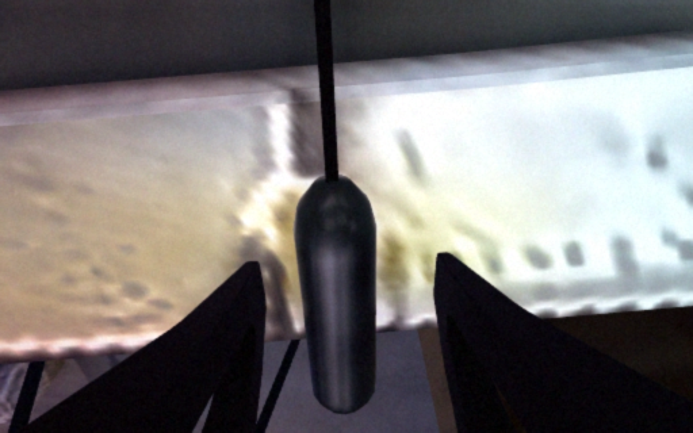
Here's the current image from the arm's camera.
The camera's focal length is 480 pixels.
distance from camera to pixel (x=613, y=50)?
About 10.1cm.
how far apart pixel (x=517, y=322) and pixel (x=394, y=229)
About 4.6cm.
How far off is pixel (x=337, y=278) from whoever took this picture?
About 9.9cm.
Identify whichever of pixel (x=270, y=210) and pixel (x=517, y=322) lies farther from the camera.
Pixel (x=270, y=210).
How far is pixel (x=270, y=210) from pixel (x=635, y=144)?
About 8.3cm.
